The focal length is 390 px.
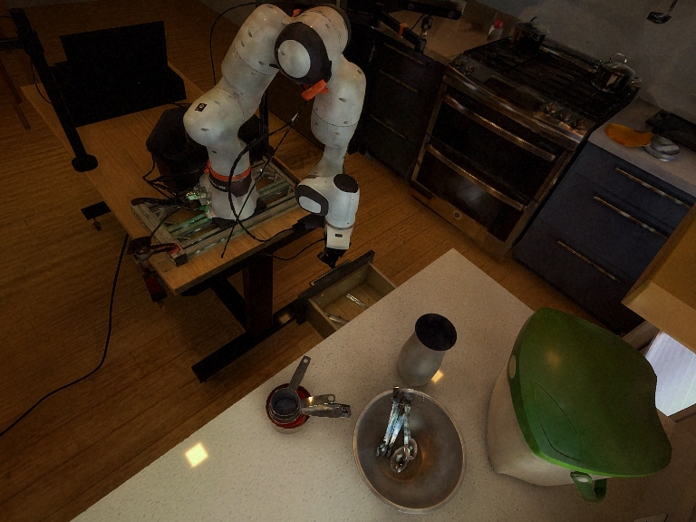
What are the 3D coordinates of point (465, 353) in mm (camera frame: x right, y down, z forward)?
(266, 210, 885)

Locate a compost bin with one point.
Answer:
[600, 405]

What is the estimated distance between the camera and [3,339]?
167.7 cm

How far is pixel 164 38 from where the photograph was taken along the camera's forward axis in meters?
1.457

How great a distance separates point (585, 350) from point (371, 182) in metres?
2.200

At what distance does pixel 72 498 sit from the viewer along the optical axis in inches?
53.31

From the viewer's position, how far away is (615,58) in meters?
2.027

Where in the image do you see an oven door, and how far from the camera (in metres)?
(545, 156), 1.783 metres

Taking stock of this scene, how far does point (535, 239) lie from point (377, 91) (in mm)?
1297

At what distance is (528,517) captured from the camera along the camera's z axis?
2.259 ft

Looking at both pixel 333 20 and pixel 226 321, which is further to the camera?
pixel 226 321

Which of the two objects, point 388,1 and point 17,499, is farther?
point 388,1

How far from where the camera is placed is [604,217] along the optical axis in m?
1.829

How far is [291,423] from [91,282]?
1693 millimetres

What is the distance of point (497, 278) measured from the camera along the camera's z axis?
7.547 ft

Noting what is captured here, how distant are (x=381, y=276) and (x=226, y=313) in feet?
3.151

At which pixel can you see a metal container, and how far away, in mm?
[416,364], 754 mm

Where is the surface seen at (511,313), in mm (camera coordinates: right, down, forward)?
(409, 130, 979)

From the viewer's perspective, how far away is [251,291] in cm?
140.8

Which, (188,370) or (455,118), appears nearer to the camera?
(188,370)

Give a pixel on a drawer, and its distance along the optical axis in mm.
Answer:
(577,274), 2059 mm
